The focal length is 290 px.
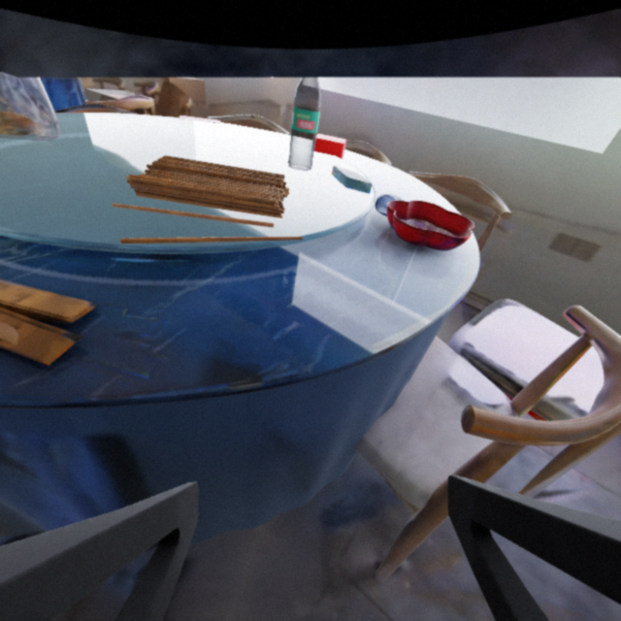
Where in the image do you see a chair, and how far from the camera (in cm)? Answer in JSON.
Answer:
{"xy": [453, 405], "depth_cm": 70.3}

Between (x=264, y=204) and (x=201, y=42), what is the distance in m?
0.517

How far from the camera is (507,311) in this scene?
1.041 metres

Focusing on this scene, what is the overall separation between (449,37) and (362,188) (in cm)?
75.3

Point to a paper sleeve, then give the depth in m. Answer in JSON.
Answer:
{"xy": [54, 344], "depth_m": 0.273}

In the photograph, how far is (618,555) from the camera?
0.048m

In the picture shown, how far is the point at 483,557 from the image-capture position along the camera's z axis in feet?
0.270

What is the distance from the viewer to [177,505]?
8.7 centimetres

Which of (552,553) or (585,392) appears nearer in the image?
(552,553)

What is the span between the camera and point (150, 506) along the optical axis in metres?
0.075

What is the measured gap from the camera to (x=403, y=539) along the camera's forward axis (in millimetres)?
609

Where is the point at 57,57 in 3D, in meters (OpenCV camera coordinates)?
(-0.013, -0.013, 0.014)

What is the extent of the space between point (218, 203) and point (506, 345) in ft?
2.949

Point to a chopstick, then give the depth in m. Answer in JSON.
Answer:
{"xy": [271, 225], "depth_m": 0.479}

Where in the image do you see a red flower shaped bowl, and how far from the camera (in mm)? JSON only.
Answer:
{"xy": [431, 219], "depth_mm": 679}

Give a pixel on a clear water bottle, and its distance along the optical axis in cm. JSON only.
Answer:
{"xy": [306, 102], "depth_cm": 67.3}

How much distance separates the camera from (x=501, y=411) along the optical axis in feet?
2.338

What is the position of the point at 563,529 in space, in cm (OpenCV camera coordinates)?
(5.0, 4.4, 5.8)

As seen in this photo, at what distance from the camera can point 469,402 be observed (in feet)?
2.355

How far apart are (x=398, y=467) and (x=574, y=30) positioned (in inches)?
26.01

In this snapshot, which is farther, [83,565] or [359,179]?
[359,179]

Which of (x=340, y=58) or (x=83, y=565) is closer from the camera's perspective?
(x=340, y=58)
